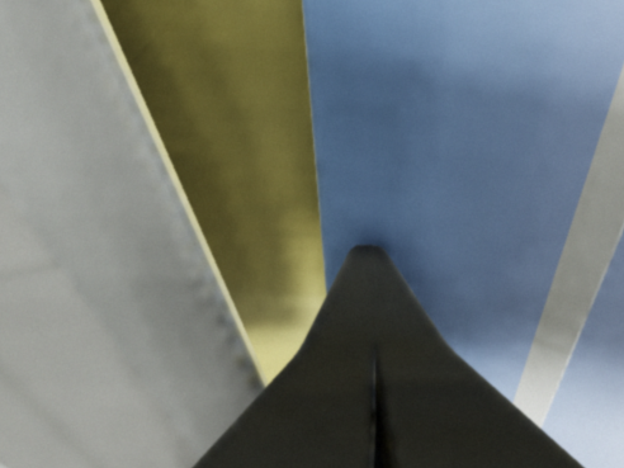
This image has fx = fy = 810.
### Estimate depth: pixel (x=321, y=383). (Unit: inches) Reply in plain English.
The camera is separated from pixel (x=321, y=383) by 2.9 inches.

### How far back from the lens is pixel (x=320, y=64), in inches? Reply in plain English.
From the lens, pixel (x=320, y=64) is about 3.5 inches away.

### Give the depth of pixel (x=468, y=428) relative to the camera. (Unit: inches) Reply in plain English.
The camera sees pixel (x=468, y=428) at a depth of 2.6 inches.

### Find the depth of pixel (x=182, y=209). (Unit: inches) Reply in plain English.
Pixel (x=182, y=209) has a depth from the camera of 2.5 inches.

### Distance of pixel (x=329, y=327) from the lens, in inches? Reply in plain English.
The z-distance from the camera to pixel (x=329, y=327) is 3.4 inches.

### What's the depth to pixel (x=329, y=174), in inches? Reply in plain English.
From the lens, pixel (x=329, y=174) is about 4.1 inches away.

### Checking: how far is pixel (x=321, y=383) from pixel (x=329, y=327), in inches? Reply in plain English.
The 3D distance between pixel (x=321, y=383) and pixel (x=329, y=327) comes to 0.5 inches.

